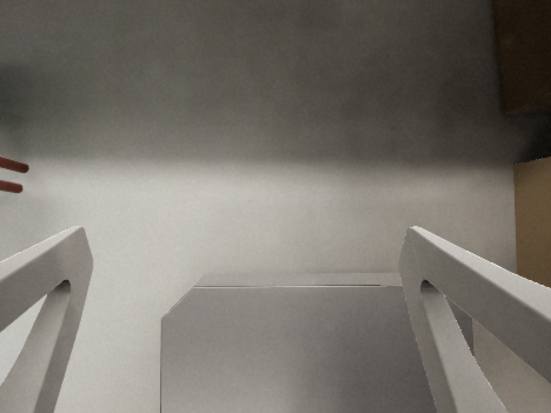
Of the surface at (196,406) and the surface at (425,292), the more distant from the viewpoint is the surface at (196,406).
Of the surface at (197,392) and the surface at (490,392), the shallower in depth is the surface at (490,392).
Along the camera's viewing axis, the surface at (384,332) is 80.3 centimetres out.
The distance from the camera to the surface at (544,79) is 96.4 centimetres.
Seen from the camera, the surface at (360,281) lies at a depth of 85.3 centimetres.
